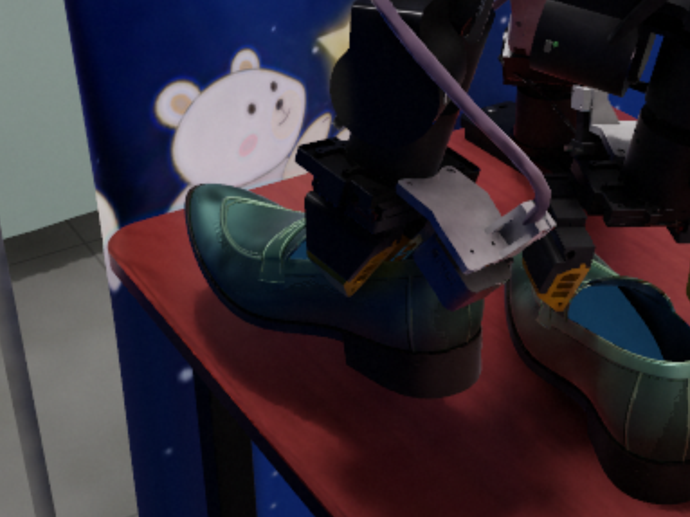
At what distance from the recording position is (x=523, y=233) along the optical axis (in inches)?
26.69

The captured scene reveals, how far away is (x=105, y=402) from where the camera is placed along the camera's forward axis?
2067mm

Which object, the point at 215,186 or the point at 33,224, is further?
the point at 33,224

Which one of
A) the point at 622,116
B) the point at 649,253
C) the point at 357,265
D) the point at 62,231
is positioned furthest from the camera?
the point at 62,231

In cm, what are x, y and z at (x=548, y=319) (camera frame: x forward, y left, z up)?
(85.3, -14.4, -4.3)

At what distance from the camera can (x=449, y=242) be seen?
0.66 meters

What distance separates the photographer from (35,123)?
220.9 cm

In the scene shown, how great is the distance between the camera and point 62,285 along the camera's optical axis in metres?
2.39

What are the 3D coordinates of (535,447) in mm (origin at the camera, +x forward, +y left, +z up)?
(822, -130, -129)

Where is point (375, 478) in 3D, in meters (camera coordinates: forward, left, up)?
(0.798, -0.020, -0.146)

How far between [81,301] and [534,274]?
5.551ft

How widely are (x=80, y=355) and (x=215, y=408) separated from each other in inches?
43.89

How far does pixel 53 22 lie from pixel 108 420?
0.72 meters

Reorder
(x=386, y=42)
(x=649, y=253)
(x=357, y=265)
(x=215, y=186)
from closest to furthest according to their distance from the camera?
(x=386, y=42)
(x=357, y=265)
(x=215, y=186)
(x=649, y=253)

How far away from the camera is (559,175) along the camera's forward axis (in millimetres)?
777

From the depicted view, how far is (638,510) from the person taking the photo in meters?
0.77

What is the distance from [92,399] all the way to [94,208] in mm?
451

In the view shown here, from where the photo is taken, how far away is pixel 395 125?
59.7cm

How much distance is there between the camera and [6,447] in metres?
1.97

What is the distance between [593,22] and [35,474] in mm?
836

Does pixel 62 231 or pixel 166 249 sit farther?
pixel 62 231

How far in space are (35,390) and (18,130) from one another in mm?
479

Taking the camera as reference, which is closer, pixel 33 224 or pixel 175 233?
pixel 175 233
